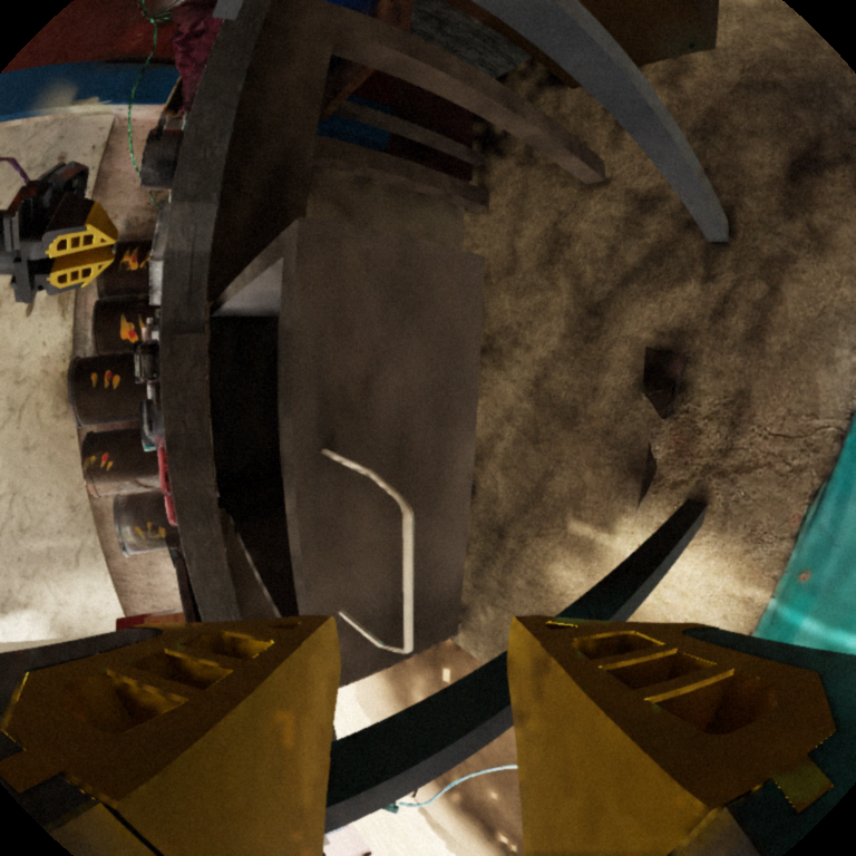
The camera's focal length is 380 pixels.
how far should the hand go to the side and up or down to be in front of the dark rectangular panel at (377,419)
Left by 17 mm, up by 36 mm
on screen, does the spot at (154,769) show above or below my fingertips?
Below
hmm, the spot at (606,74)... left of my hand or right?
Right
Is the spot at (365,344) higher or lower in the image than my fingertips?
Higher
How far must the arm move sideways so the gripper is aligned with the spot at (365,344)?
Left by 20 mm
